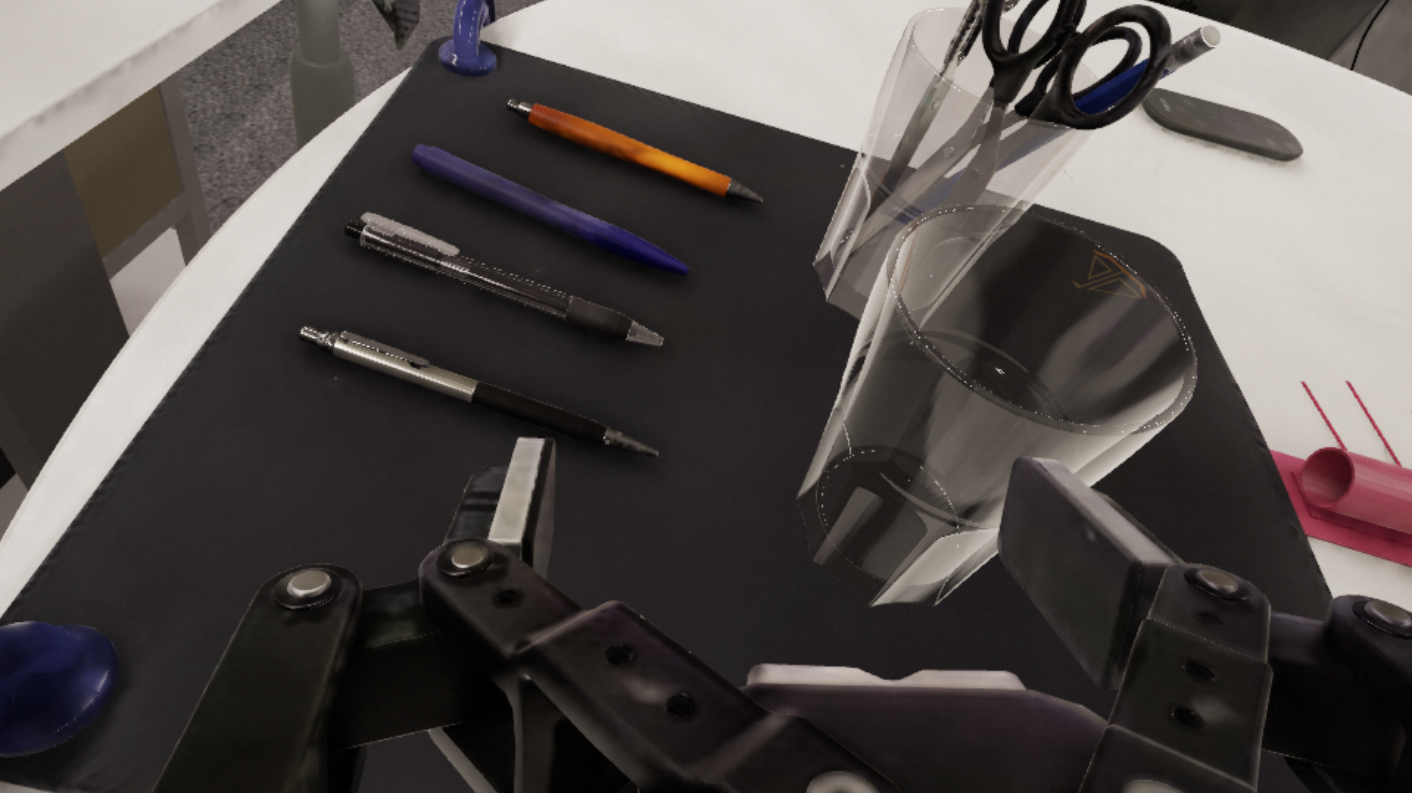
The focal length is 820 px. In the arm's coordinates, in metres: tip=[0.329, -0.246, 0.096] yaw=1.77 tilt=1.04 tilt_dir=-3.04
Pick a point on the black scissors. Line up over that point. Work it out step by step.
Black scissors: at (1060, 99)
Where the gripper would land: (651, 659)
Offset right in the image ≈ 0.110 m
Offset up in the image ≈ 0.145 m
Image right, in the arm's axes = (cos(yaw), sin(yaw)) = (cos(1.77), sin(1.77)) = (-0.198, 0.980)
Image up, in the arm's axes = (-sin(yaw), cos(yaw)) = (-0.980, -0.198)
Move = offset right × image right + offset up × image up = 0.110 × (-0.198, 0.980) + 0.145 × (-0.980, -0.198) = (-0.164, 0.079) m
Target = tip + move = (0.329, -0.246) + (-0.164, 0.079) = (0.165, -0.167) m
Distance to move = √((-0.164)² + 0.079²) = 0.182 m
Lined up before moving (within 0.02 m)? 0.182 ≥ 0.02, so no
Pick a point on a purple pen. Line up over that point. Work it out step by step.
Purple pen: at (638, 253)
Where the gripper would land: (651, 659)
Offset right in the image ≈ -0.008 m
Offset up in the image ≈ 0.167 m
Image right, in the arm's axes = (cos(yaw), sin(yaw)) = (cos(1.77), sin(1.77)) = (-0.198, 0.980)
Image up, in the arm's axes = (-sin(yaw), cos(yaw)) = (-0.980, -0.198)
Move = offset right × image right + offset up × image up = -0.008 × (-0.198, 0.980) + 0.167 × (-0.980, -0.198) = (-0.162, -0.041) m
Target = tip + move = (0.329, -0.246) + (-0.162, -0.041) = (0.167, -0.287) m
Distance to move = √((-0.162)² + (-0.041)²) = 0.167 m
Lined up before moving (within 0.02 m)? 0.167 ≥ 0.02, so no
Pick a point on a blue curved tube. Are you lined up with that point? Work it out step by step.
Blue curved tube: at (11, 705)
Where the gripper would land: (651, 659)
Offset right in the image ≈ -0.157 m
Offset up in the image ≈ -0.026 m
Image right, in the arm's axes = (cos(yaw), sin(yaw)) = (cos(1.77), sin(1.77)) = (-0.198, 0.980)
Image up, in the arm's axes = (-sin(yaw), cos(yaw)) = (-0.980, -0.198)
Move = offset right × image right + offset up × image up = -0.157 × (-0.198, 0.980) + (-0.026) × (-0.980, -0.198) = (0.057, -0.149) m
Target = tip + move = (0.329, -0.246) + (0.057, -0.149) = (0.386, -0.395) m
Distance to move = √(0.057² + (-0.149)²) = 0.160 m
Lined up (within 0.02 m)? 0.160 ≥ 0.02, so no
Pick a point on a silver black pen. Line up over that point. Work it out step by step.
Silver black pen: at (580, 431)
Where the gripper would land: (651, 659)
Offset right in the image ≈ -0.027 m
Offset up in the image ≈ 0.073 m
Image right, in the arm's axes = (cos(yaw), sin(yaw)) = (cos(1.77), sin(1.77)) = (-0.198, 0.980)
Image up, in the arm's axes = (-sin(yaw), cos(yaw)) = (-0.980, -0.198)
Move = offset right × image right + offset up × image up = -0.027 × (-0.198, 0.980) + 0.073 × (-0.980, -0.198) = (-0.066, -0.041) m
Target = tip + move = (0.329, -0.246) + (-0.066, -0.041) = (0.263, -0.287) m
Distance to move = √((-0.066)² + (-0.041)²) = 0.078 m
Lined up before moving (within 0.02 m)? 0.078 ≥ 0.02, so no
